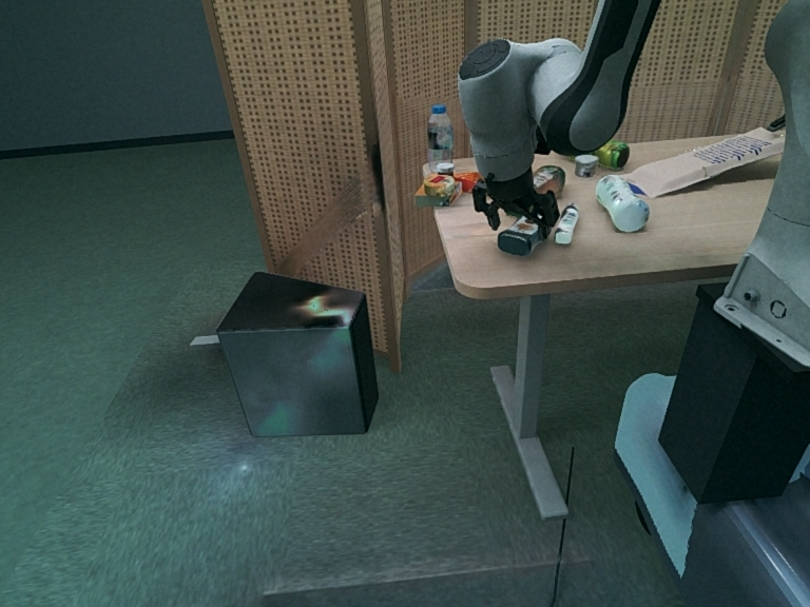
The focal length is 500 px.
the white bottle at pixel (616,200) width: 55mm.
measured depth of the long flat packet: 1140mm.
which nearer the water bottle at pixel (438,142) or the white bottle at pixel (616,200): The white bottle.
